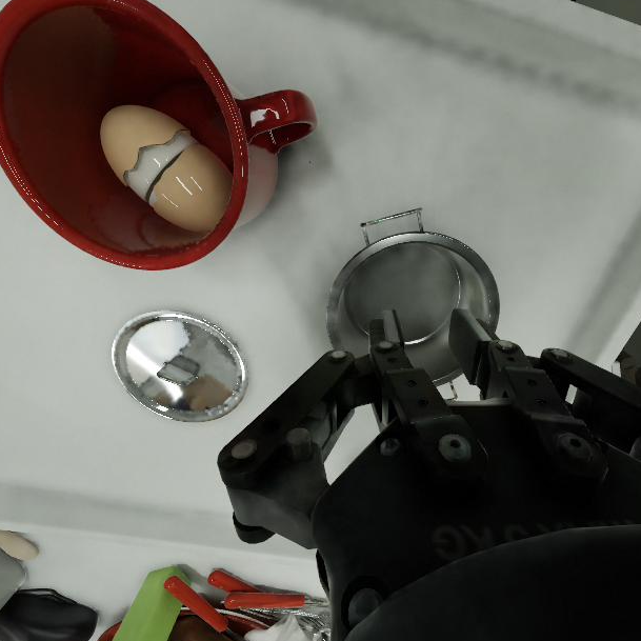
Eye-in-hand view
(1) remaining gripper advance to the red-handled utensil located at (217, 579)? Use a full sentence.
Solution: The fingertips would draw even with the red-handled utensil located at (217, 579) after a forward move of 0.056m.
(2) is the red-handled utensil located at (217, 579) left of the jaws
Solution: Yep.
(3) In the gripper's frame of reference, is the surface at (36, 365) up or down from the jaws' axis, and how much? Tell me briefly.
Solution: Go 0.061m down.
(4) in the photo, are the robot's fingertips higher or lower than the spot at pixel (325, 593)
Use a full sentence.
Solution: The robot's fingertips are higher in the photo.
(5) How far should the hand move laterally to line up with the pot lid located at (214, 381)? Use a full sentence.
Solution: The lateral shift required before the jaws line up with the pot lid located at (214, 381) is 0.148m to the left.
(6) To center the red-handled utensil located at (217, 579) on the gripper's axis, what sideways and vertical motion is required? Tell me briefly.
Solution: Go 0.191m to the left and 0.330m down.
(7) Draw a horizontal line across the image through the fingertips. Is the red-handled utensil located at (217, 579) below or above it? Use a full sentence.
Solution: In the image, the red-handled utensil located at (217, 579) is below the fingertips.
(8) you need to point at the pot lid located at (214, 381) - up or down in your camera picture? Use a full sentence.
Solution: Pointing the TCP at the pot lid located at (214, 381) means moving it in the image down.
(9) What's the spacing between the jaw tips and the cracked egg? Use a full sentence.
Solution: The Euclidean distance from the gripper fingertips to the cracked egg is 0.139m.
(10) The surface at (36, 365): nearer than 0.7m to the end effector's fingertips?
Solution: Yep.
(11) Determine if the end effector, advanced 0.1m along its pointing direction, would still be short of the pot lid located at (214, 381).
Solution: Nope.
